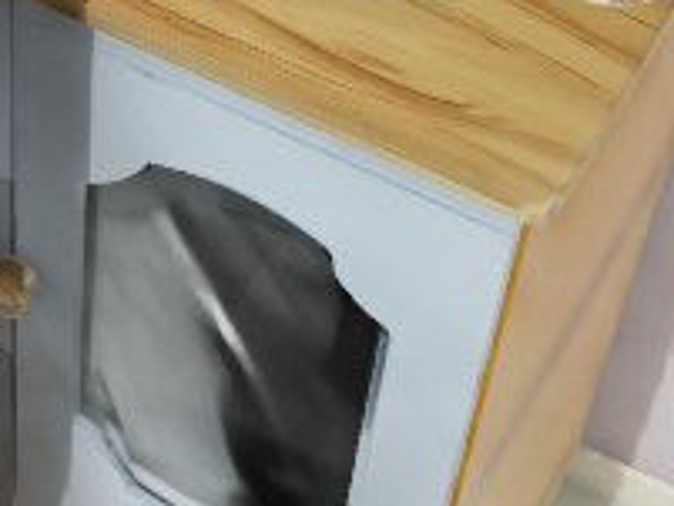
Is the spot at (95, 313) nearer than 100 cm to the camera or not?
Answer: no
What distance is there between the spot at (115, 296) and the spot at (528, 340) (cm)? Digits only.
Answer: 28
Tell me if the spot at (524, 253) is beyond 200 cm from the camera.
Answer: no
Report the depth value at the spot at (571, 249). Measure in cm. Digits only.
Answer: 167
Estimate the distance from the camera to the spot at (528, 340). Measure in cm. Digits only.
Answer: 167
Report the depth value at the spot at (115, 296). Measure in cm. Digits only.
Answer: 171
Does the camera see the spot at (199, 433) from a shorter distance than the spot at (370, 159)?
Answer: no
